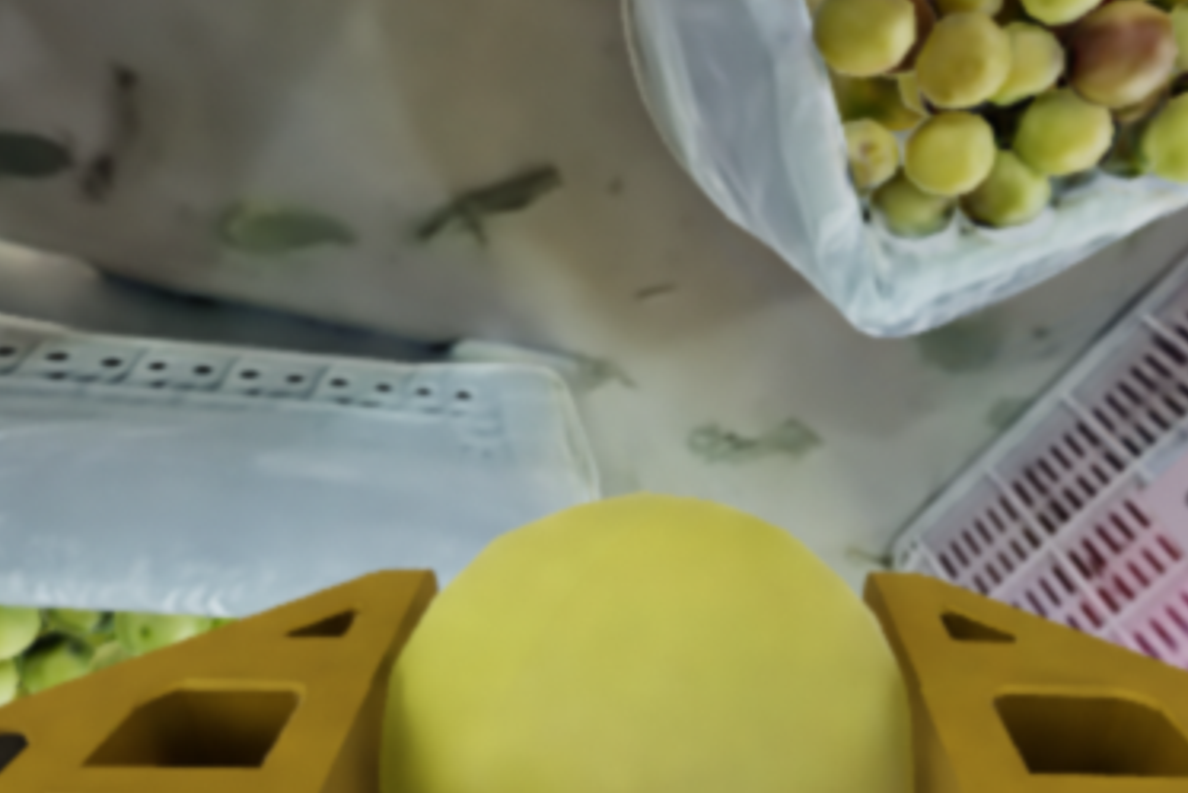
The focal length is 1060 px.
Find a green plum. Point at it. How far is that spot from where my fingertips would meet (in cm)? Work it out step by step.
Where the fingertips would meet: pixel (650, 604), depth ~ 9.5 cm
Green plum: pixel (721, 781), depth ~ 6.2 cm
Forward = object depth - fingertip depth = 6.2 - 9.5 = -3.3 cm
Right of the fingertips ~ 0.3 cm
Down from the fingertips ~ 0.2 cm
Straight-line distance = sqrt(forward**2 + right**2 + down**2) = sqrt((-3.3)**2 + 0.3**2 + 0.2**2) = 3.3 cm
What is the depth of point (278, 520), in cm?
54.2
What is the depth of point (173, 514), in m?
0.53
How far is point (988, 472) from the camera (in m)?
0.88
